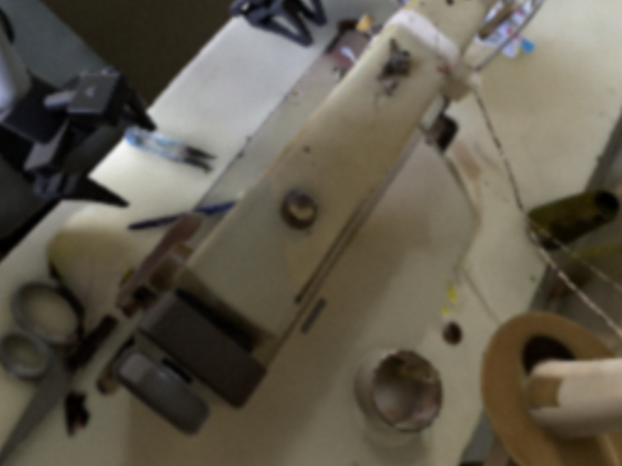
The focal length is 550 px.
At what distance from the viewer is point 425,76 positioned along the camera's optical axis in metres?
0.506

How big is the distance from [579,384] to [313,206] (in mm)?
209

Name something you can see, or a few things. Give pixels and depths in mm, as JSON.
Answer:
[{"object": "cream sewing machine", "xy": [274, 235], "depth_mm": 423}, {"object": "dark grey shears", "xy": [37, 411], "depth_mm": 529}, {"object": "thread stand", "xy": [508, 364], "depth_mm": 434}, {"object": "olive green thread cone", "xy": [581, 208], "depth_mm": 686}, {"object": "short open cylindrical container", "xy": [411, 408], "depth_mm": 659}]

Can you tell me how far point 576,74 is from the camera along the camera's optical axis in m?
0.876

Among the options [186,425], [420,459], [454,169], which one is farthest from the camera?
[454,169]

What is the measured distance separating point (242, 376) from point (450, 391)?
0.367m

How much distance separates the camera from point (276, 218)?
428 mm

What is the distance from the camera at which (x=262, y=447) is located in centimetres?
59.7

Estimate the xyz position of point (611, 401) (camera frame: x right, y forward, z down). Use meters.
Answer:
(0.176, 0.364, 0.098)

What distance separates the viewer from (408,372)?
24.28 inches

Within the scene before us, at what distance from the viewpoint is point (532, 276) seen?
2.484 ft

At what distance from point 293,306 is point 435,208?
0.372 meters

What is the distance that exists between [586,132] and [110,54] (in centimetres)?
119.4

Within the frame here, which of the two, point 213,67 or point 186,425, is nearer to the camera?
point 186,425

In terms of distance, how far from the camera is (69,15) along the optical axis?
4.772 feet

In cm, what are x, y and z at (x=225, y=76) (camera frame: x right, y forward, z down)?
(-11.1, 68.9, -20.1)

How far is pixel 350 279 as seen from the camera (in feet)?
2.215
